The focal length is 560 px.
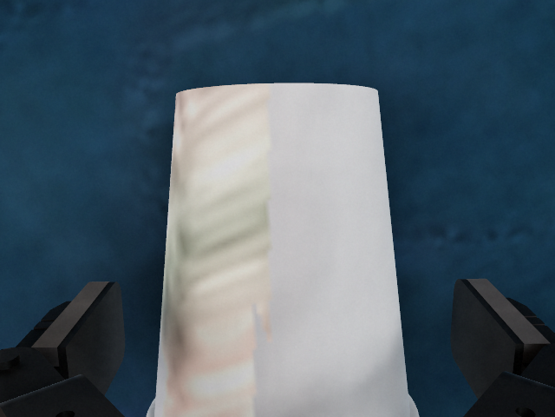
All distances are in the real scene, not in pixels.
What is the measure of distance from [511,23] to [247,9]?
7.8cm

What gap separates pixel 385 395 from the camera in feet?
0.425

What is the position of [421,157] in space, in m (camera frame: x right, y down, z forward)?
(0.045, -0.016, 0.174)

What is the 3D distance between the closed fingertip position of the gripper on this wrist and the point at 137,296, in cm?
6.0

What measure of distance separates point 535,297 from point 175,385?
123 mm

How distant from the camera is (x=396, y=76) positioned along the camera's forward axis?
6.63 inches

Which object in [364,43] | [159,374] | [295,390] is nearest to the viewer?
[295,390]

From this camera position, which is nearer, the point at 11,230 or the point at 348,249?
the point at 348,249

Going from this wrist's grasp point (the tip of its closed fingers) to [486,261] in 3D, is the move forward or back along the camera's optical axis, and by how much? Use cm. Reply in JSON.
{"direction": "forward", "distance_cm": 3.2}

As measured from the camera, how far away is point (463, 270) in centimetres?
18.3

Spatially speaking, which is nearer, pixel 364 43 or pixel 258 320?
pixel 258 320

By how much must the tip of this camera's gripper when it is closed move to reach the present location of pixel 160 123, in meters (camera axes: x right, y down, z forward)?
(-0.038, -0.052, 0.021)

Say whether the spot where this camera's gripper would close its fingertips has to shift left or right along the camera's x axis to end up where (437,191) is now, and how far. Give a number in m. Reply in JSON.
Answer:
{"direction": "right", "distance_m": 0.048}

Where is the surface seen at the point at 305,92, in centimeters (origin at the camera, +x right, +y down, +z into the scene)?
(0.6, -2.5, 12.0)

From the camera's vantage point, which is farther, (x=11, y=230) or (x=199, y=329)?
(x=11, y=230)

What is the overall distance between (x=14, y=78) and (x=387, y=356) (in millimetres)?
133

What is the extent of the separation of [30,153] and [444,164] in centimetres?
12.9

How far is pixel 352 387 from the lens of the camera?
0.123m

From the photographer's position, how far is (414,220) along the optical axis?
179 millimetres

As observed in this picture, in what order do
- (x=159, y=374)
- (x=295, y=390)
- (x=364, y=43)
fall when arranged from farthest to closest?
1. (x=364, y=43)
2. (x=159, y=374)
3. (x=295, y=390)

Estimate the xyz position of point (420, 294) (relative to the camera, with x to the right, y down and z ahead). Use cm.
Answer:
(4.7, 2.8, 18.5)

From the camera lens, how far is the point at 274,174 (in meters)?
0.119

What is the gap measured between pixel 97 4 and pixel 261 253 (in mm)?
95

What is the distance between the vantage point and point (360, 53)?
167mm

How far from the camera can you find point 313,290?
12.0cm

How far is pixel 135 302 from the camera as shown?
0.185 m

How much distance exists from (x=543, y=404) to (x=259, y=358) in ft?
0.194
